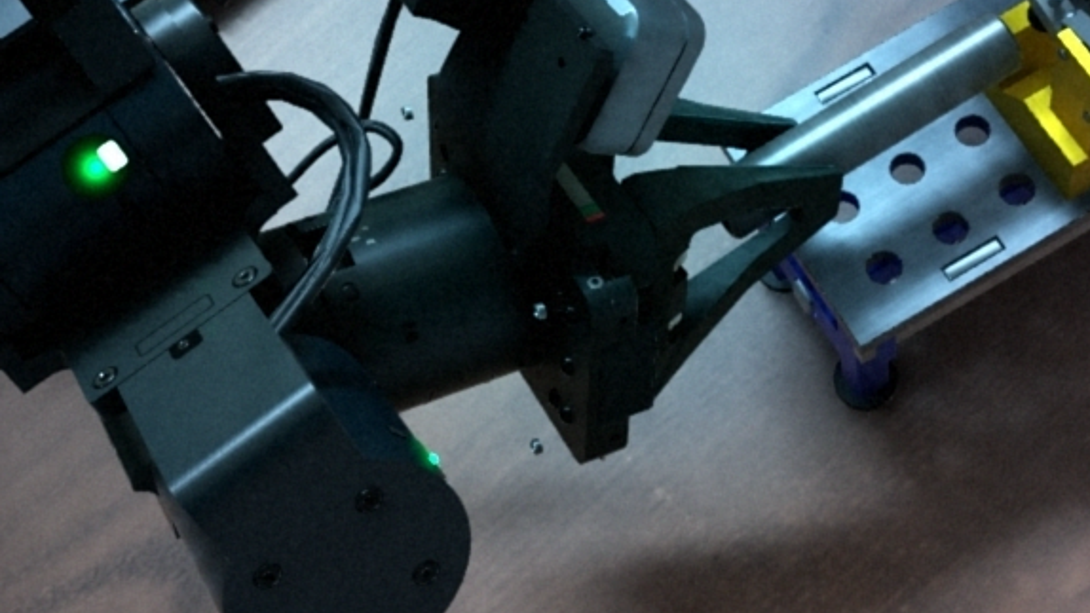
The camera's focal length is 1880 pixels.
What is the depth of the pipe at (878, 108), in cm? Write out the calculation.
True size ≈ 2.0 cm
Edges: (864, 83), (899, 142)
Size in pixels = √((899 − 864)² + (142 − 83)²) = 69 px
Distance = focal length × true size ÷ size in pixels = 1880 × 2.0 ÷ 69 = 54.5 cm
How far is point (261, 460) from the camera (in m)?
0.39
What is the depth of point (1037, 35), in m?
0.57
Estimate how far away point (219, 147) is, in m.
0.43
